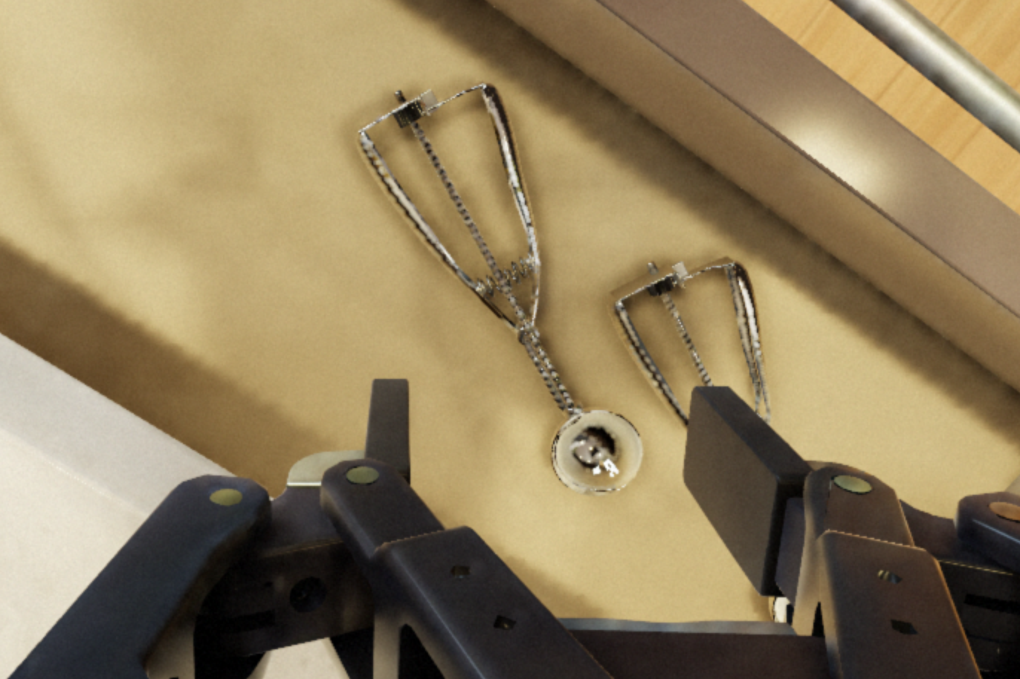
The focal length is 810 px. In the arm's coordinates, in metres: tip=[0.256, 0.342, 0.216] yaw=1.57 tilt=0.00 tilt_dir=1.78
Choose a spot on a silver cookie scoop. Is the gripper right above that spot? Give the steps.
Silver cookie scoop: pixel (579, 452)
Where the gripper would land: (461, 221)
Offset right in the image: about 0.061 m
Offset up in the image: about -0.112 m
Image right, in the arm's axes = (cos(yaw), sin(yaw)) = (cos(1.57), sin(1.57)) = (0.001, 1.000)
Image up, in the arm's axes = (-sin(yaw), cos(yaw)) = (-1.000, 0.001)
Move = offset right * image right + offset up * image up = 0.061 * (0.001, 1.000) + (-0.112) * (-1.000, 0.001) = (0.112, 0.061) m
Goal = tip + move = (0.256, 0.342) + (0.112, 0.061) = (0.368, 0.403) m
Distance to move = sqrt(0.112^2 + 0.061^2) = 0.128 m
Lined up (within 0.02 m)? 0.128 >= 0.02, so no
